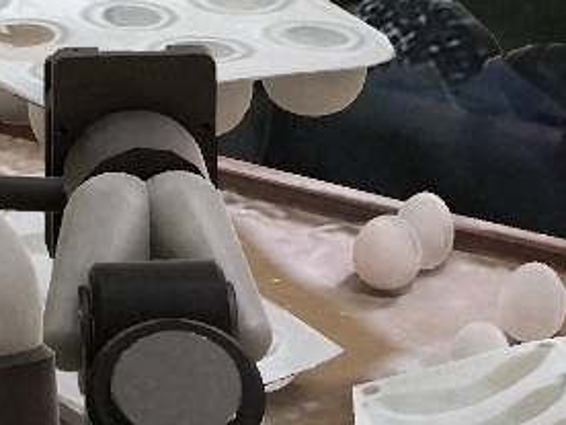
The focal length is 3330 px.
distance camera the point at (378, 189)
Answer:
2.88 m.
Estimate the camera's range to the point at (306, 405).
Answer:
1.85 m.
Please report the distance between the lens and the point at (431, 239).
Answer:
2.01 m.
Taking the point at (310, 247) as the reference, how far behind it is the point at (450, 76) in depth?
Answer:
0.78 m.
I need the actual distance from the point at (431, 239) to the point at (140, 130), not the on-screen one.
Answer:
0.73 m.
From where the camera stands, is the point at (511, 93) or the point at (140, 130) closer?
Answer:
The point at (140, 130).
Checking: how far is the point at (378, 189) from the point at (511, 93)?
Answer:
0.17 m.
